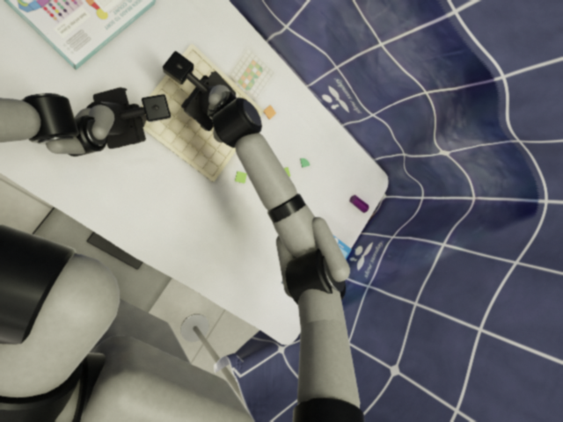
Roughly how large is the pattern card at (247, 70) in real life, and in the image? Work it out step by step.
True span ≈ 9.0 cm
Endpoints: (237, 60), (265, 87)
Span in the image = √((265 - 237)² + (87 - 60)²) = 39 px
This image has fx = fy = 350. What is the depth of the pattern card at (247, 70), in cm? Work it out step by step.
Depth = focal length × true span / span in the image = 350 × 9.0 / 39 = 80.8 cm
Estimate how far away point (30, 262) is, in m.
0.271
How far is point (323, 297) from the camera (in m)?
0.518
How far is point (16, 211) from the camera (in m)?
1.268
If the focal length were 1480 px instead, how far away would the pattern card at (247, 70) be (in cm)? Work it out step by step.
Depth = focal length × true span / span in the image = 1480 × 9.0 / 39 = 341.5 cm
